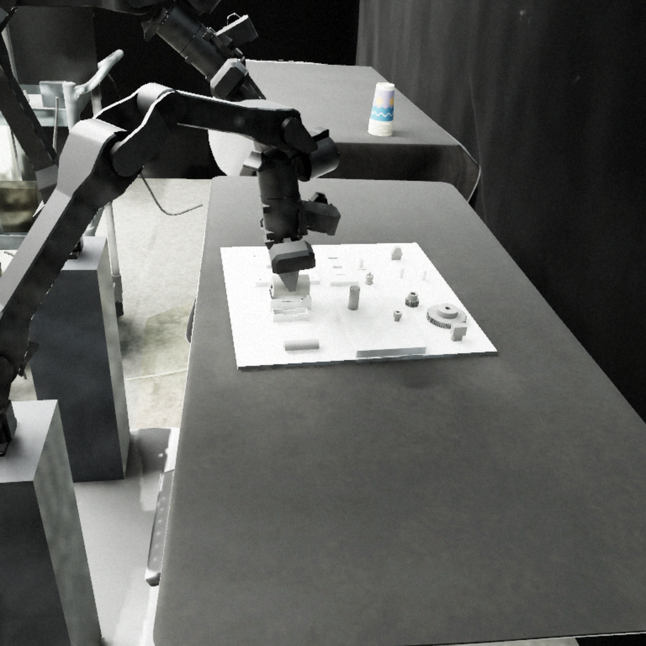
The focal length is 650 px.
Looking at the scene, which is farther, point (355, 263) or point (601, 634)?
point (355, 263)

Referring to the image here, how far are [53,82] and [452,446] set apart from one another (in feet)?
5.197

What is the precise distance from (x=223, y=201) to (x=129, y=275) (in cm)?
149.4

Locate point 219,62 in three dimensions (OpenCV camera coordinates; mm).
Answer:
(-162, -407, 1012)

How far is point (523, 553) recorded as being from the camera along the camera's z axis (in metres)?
0.653

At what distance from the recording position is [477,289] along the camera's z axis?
1.138m

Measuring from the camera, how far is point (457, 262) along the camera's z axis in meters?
1.228

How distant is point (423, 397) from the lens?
0.863 metres

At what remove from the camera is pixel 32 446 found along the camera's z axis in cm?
74.1

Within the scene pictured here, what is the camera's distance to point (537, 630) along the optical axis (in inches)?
22.86

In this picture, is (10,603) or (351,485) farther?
(10,603)

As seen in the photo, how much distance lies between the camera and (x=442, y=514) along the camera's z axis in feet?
2.264

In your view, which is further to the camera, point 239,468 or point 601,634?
point 239,468

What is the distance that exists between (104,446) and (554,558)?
37.50 inches

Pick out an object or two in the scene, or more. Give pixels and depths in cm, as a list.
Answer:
- paper cups [379, 115]: 193.0 cm
- cart [66, 120]: 172.3 cm
- large grey gear [444, 314]: 100.9 cm

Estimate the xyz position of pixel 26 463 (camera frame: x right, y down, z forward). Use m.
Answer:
(-0.328, 0.156, 0.716)

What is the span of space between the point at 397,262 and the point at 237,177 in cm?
54.8

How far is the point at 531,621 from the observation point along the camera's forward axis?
1.930 ft
